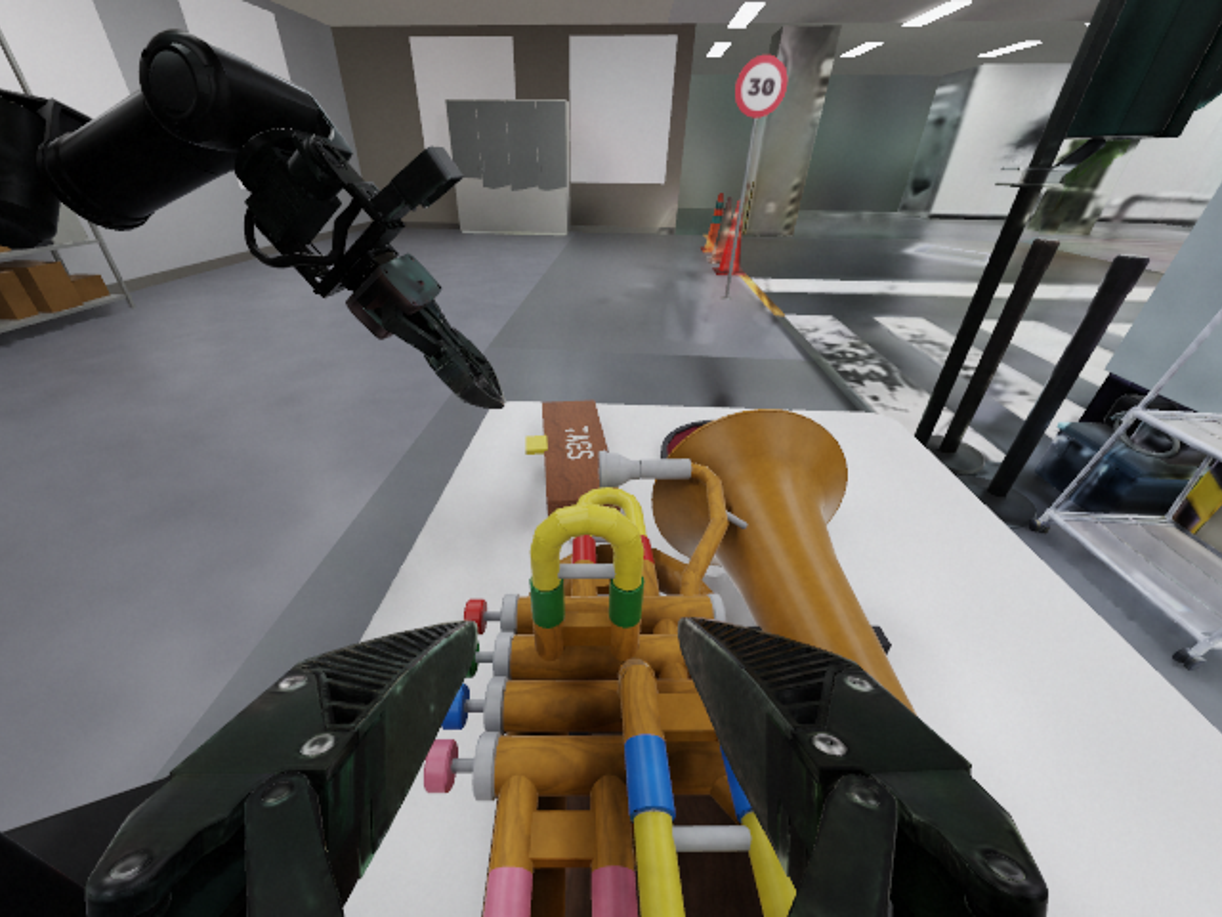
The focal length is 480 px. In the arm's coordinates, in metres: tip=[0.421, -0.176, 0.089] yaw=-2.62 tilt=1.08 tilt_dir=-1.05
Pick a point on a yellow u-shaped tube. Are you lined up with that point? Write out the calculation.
Yellow u-shaped tube: pixel (552, 541)
Spot straight below the gripper: (580, 845)
Gap right in the picture ≈ -0.009 m
Gap up in the picture ≈ 0.030 m
Picture right, in the arm's axes = (cos(yaw), sin(yaw)) = (cos(-2.62), sin(-2.62)) = (-0.867, -0.498)
Picture up, in the arm's axes = (-sin(yaw), cos(yaw)) = (0.498, -0.867)
Move = gap right · picture right + gap up · picture up = -0.009 · (-0.867, -0.498) + 0.030 · (0.498, -0.867) = (0.023, -0.022) m
New position = tip + move = (0.421, -0.176) + (0.023, -0.022) = (0.444, -0.198) m
Length of the move = √(0.023² + (-0.022)²) = 0.032 m
Lined up (within 0.02 m)? 0.032 ≥ 0.02, so no
